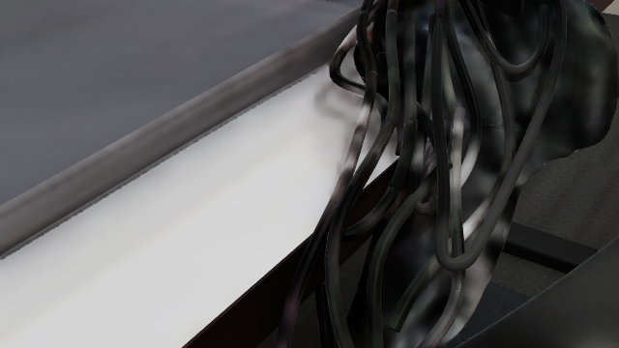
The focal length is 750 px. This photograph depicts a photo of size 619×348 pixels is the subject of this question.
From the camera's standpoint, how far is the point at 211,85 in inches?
15.37

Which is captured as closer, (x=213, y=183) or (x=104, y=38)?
(x=213, y=183)

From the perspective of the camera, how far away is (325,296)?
27.4 cm

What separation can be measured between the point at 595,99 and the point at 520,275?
1.105 metres

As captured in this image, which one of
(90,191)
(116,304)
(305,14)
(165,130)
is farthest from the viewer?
(305,14)

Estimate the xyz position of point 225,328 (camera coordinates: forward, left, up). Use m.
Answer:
(0.247, 0.028, -0.051)

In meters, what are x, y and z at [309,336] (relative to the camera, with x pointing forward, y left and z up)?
(1.308, -0.001, -0.285)

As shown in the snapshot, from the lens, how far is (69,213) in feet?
0.953

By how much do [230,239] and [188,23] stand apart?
0.759 ft

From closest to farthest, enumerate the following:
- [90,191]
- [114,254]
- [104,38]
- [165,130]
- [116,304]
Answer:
1. [116,304]
2. [114,254]
3. [90,191]
4. [165,130]
5. [104,38]

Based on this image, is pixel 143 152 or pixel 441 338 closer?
pixel 441 338

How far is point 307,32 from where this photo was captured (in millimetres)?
454

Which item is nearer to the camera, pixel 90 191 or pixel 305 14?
pixel 90 191

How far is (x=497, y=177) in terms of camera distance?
0.333 metres

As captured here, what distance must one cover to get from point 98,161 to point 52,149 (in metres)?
0.059

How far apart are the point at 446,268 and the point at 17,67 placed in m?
0.275

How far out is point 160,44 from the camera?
441 mm

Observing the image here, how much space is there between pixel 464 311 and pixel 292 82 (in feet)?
0.526

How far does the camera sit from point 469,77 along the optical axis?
0.360 metres

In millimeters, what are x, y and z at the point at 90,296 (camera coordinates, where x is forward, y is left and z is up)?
(253, 74, -41)

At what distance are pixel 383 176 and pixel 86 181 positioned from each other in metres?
0.121

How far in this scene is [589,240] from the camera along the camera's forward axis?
1.530 meters

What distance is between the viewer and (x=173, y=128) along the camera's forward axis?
32.1 centimetres
